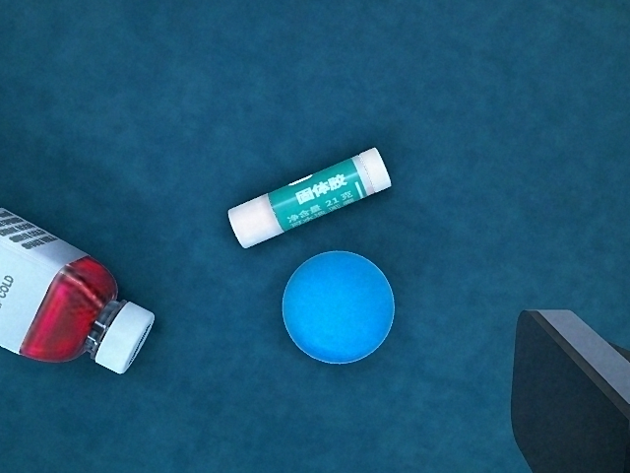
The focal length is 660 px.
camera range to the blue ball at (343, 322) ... 0.350 m.
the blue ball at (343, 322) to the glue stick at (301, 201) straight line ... 0.076 m.
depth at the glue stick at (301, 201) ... 0.381 m.
